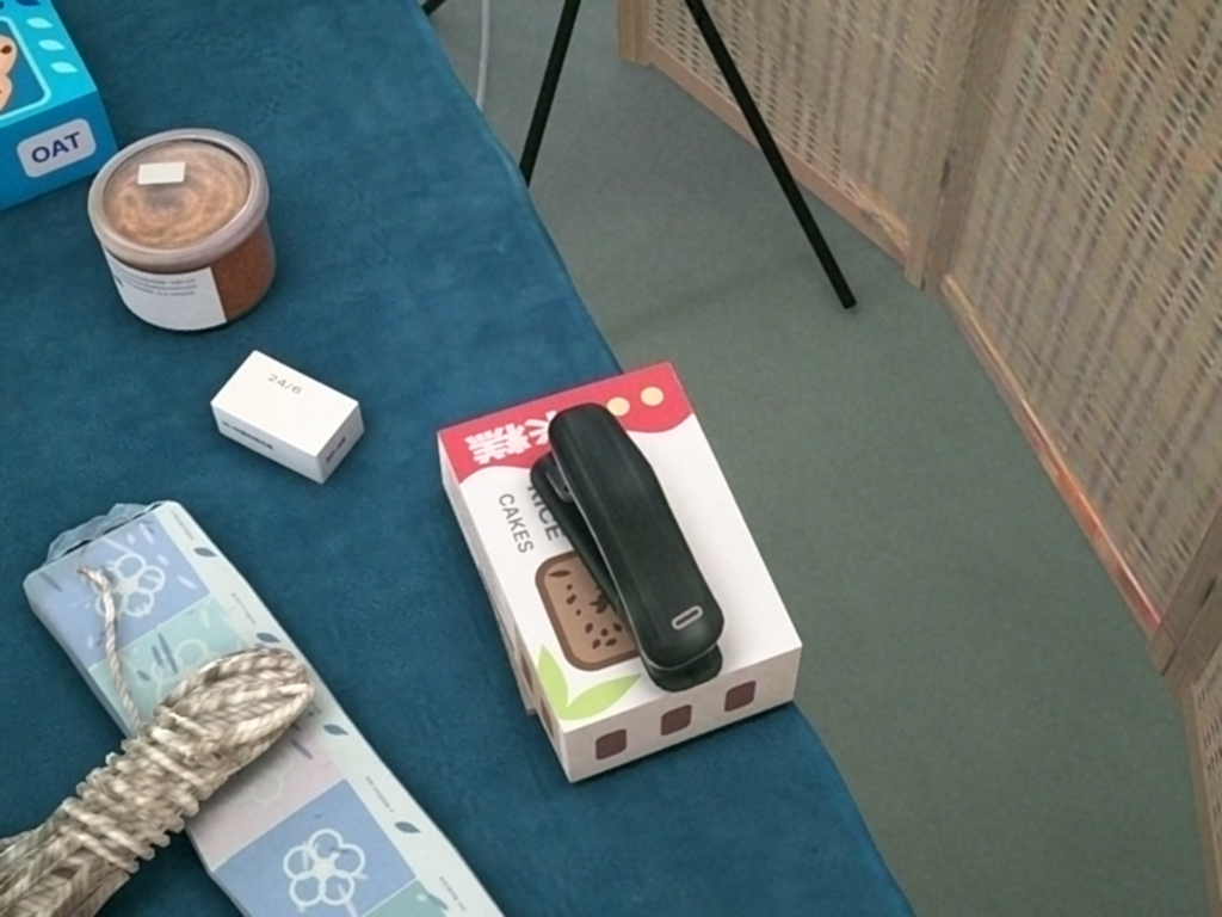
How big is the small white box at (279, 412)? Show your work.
Real span ~ 6.8 cm
Opposite edges: (225, 385), (350, 448)
Span in the image = sqrt((350 - 225)**2 + (448 - 385)**2) = 140 px
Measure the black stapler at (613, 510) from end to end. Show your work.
Real span ~ 12.9 cm
Opposite edges: (554, 415), (715, 676)
Span in the image = sqrt((715 - 554)**2 + (676 - 415)**2) = 307 px
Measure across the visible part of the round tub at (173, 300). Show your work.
Real span ~ 8.1 cm
Opposite edges: (119, 293), (276, 264)
Span in the image = sqrt((276 - 119)**2 + (293 - 264)**2) = 160 px
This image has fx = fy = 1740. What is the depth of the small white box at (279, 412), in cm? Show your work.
Distance = focal length * real span / span in the image = 1740 * 6.8 / 140 = 84.5 cm
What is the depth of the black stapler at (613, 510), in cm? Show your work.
Distance = focal length * real span / span in the image = 1740 * 12.9 / 307 = 73.1 cm
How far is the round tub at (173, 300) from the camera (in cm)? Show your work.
Distance = focal length * real span / span in the image = 1740 * 8.1 / 160 = 88.1 cm
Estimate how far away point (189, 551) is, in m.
0.80
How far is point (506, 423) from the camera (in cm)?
80.0
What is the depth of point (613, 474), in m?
0.73
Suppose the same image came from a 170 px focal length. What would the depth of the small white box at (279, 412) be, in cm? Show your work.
Distance = focal length * real span / span in the image = 170 * 6.8 / 140 = 8.3 cm
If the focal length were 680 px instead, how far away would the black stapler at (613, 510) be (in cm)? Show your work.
Distance = focal length * real span / span in the image = 680 * 12.9 / 307 = 28.6 cm
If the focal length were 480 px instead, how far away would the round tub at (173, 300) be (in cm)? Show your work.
Distance = focal length * real span / span in the image = 480 * 8.1 / 160 = 24.3 cm
